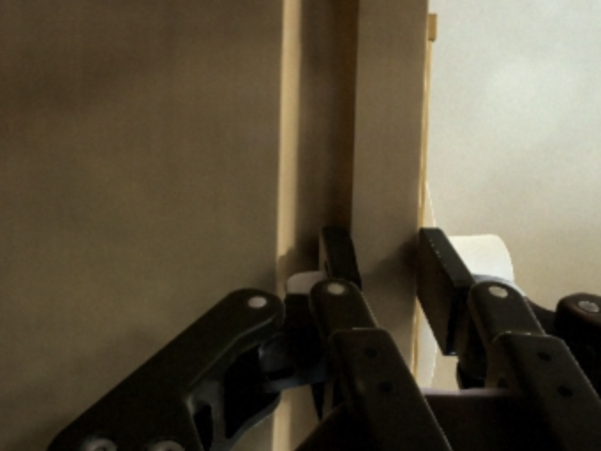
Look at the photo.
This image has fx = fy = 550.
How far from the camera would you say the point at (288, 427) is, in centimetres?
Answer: roughly 18.5 centimetres
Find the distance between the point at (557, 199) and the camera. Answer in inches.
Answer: roughly 45.3 inches
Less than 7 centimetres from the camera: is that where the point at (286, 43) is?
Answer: no
